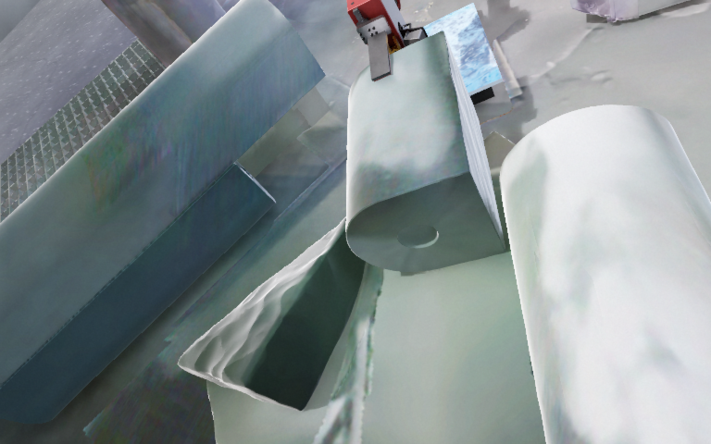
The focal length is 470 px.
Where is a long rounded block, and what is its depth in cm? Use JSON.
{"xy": [193, 112], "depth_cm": 74.9}
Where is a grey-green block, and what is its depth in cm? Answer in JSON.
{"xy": [421, 205], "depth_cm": 47.5}
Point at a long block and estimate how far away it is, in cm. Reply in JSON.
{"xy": [188, 253], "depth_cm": 86.0}
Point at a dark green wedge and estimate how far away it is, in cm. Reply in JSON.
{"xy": [291, 326], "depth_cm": 52.0}
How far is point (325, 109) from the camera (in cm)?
106.0
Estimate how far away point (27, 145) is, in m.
1.476
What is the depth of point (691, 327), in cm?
28.6
